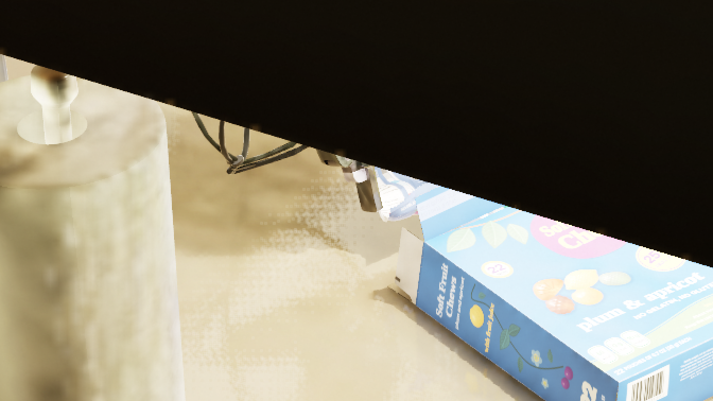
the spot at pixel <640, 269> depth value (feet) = 4.7
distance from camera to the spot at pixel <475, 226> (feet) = 4.8
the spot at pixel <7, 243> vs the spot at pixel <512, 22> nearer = spot at pixel <512, 22>
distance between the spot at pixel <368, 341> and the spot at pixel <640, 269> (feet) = 0.7
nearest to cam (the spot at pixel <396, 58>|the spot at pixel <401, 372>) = spot at pixel <396, 58>
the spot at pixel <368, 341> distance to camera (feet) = 4.7
